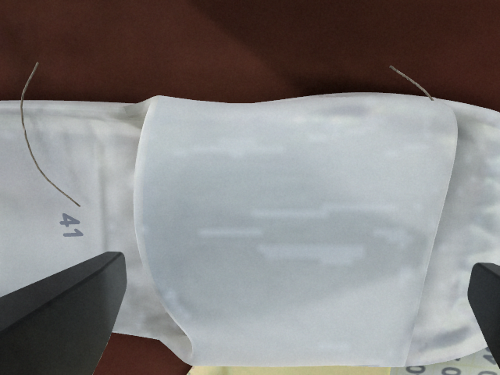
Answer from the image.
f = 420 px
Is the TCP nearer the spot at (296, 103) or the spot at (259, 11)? Looks like the spot at (296, 103).
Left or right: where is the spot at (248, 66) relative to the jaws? The answer is left.
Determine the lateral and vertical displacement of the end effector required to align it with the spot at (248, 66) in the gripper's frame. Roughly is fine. Move the gripper 1 centimeter to the left and 5 centimeters up.
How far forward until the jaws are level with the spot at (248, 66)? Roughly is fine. Around 5 centimeters to go.
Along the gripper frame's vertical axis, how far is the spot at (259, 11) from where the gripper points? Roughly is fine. The up/down offset of the spot at (259, 11) from the tool axis, in the tool frame, is 7 centimeters up.
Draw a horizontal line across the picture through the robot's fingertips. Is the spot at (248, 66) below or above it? In the picture, the spot at (248, 66) is above the robot's fingertips.
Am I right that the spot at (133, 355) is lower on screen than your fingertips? Yes.
